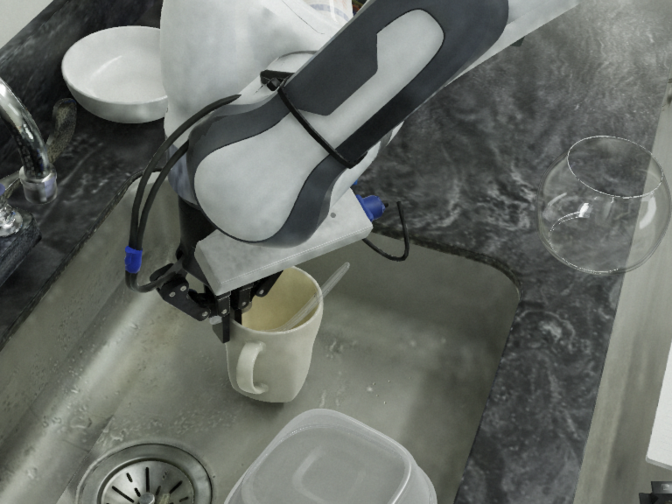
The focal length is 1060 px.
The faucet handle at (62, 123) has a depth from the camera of 95.8 cm.
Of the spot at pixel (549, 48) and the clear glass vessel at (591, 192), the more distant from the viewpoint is the spot at pixel (549, 48).
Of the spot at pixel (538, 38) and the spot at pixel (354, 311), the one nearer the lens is the spot at pixel (354, 311).
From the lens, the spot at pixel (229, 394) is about 104.8 cm away.
